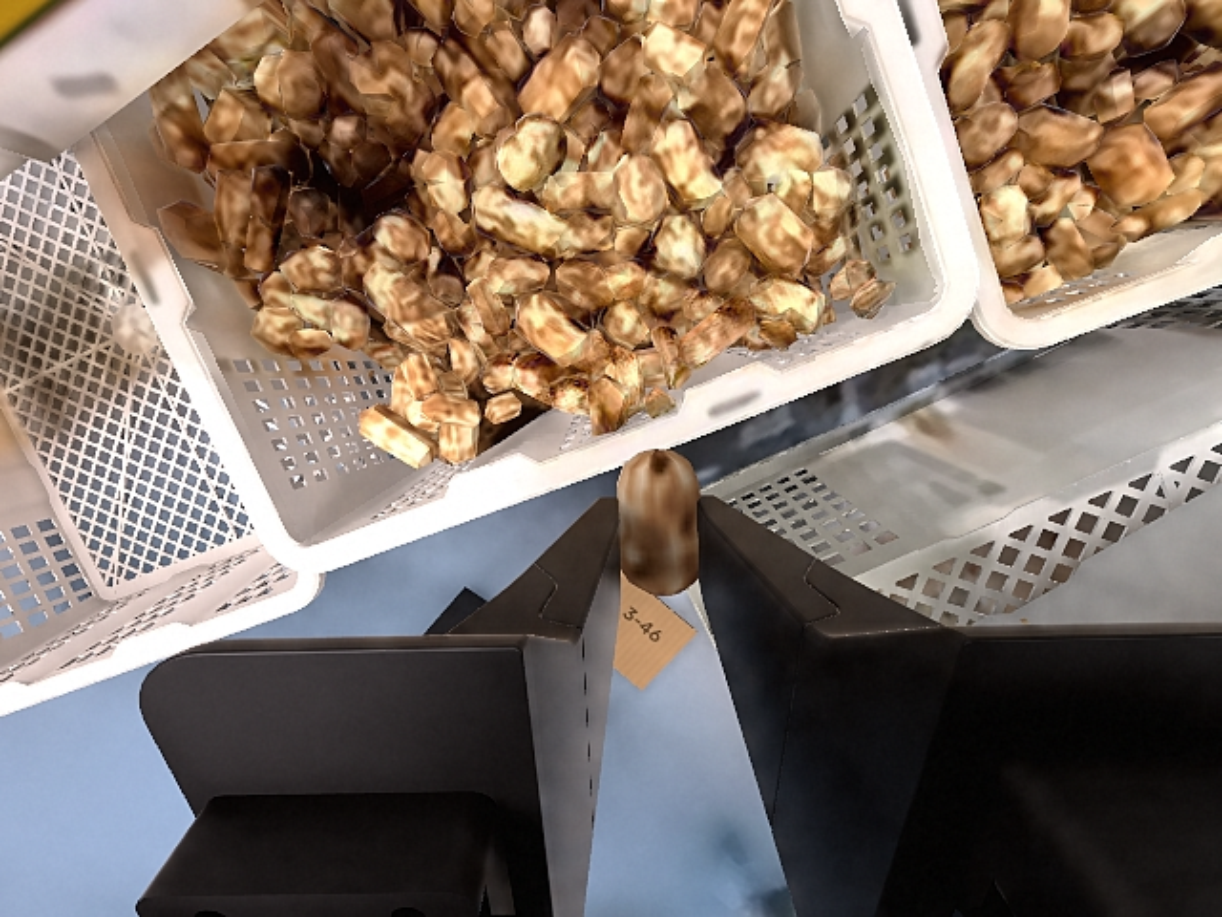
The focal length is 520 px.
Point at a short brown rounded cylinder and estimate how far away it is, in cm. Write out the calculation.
Pixel: (661, 570)
Edge pixels: (658, 449), (658, 595)
Apparent span = 595 - 449 = 146 px
Physical span: about 3.0 cm
Distance = focal length * physical span / apparent span = 520 * 3.0 / 146 = 10.7 cm
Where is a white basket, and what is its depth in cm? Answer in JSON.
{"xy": [1058, 442], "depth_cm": 28.2}
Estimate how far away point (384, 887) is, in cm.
3.6
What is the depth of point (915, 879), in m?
0.047
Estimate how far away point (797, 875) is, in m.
0.067
